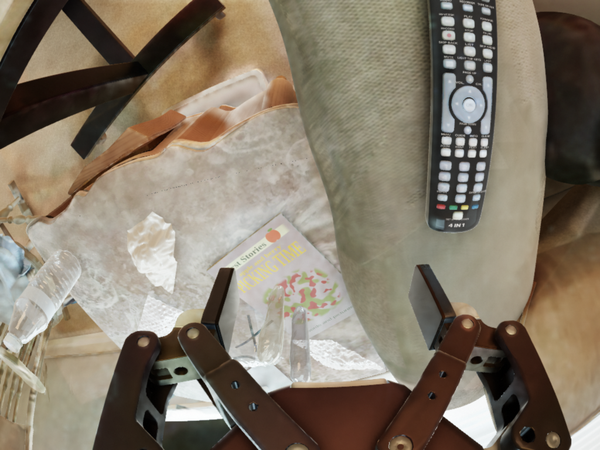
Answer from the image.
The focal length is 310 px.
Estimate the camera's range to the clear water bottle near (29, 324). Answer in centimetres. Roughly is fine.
30

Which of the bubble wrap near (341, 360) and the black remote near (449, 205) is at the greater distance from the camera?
bubble wrap

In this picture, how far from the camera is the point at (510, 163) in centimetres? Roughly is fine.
22

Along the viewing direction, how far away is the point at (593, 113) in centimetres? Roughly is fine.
17

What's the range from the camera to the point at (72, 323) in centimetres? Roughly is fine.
138

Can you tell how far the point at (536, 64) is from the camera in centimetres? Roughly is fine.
19

